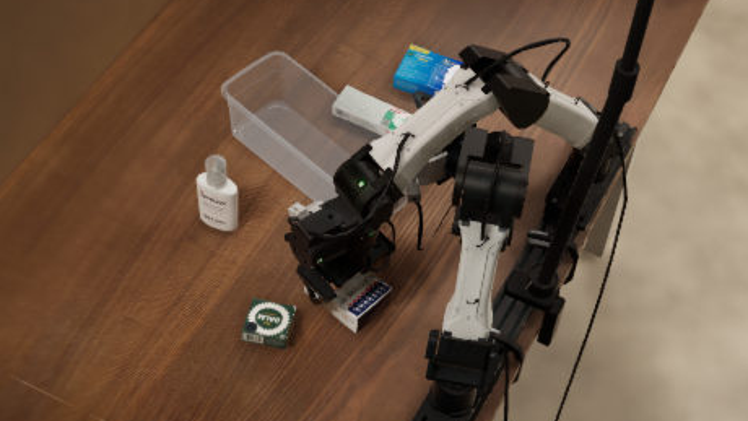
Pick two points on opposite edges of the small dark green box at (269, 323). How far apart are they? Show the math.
True span ≈ 6.9 cm
Edge pixels: (245, 318), (292, 328)
Apparent span = √((292 − 245)² + (328 − 318)²) = 48 px
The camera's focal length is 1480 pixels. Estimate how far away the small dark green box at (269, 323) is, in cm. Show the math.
Distance = focal length × true span ÷ apparent span = 1480 × 6.9 ÷ 48 = 212.8 cm
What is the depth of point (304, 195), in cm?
232.8
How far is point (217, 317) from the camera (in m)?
2.18
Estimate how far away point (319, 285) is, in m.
2.12
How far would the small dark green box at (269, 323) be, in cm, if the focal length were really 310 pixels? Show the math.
Distance = focal length × true span ÷ apparent span = 310 × 6.9 ÷ 48 = 44.6 cm
